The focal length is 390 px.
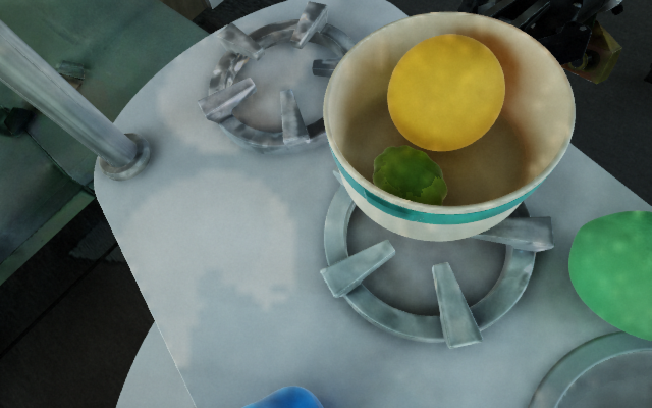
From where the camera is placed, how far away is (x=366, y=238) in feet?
0.87

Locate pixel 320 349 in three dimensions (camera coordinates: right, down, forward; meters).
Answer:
(-0.003, 0.090, 0.240)

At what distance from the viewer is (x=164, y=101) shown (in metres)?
0.34

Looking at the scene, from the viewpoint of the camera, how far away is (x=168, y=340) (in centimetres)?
25.6

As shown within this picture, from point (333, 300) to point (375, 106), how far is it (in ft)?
0.44

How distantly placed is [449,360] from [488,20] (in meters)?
0.19

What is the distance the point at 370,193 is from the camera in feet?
0.62

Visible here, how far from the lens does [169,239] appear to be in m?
0.29

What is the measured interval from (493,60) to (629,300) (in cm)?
13.4

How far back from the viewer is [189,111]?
33.3 cm

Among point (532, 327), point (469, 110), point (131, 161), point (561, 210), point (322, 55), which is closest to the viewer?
point (469, 110)

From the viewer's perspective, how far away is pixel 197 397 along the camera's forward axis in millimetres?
240

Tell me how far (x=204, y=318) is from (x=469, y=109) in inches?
8.15

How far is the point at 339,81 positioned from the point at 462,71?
0.07 meters

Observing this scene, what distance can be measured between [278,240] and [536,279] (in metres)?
0.17

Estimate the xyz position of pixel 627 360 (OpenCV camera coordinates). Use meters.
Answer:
(0.180, 0.094, 0.233)

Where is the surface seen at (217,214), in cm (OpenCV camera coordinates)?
(-8.1, 0.8, 28.9)

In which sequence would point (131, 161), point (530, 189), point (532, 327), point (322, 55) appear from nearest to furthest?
point (530, 189), point (532, 327), point (131, 161), point (322, 55)

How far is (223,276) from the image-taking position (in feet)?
0.88

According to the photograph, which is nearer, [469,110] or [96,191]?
[469,110]

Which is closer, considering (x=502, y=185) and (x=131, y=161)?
(x=502, y=185)

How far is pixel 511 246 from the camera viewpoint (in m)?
0.24

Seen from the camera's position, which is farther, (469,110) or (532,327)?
(532,327)
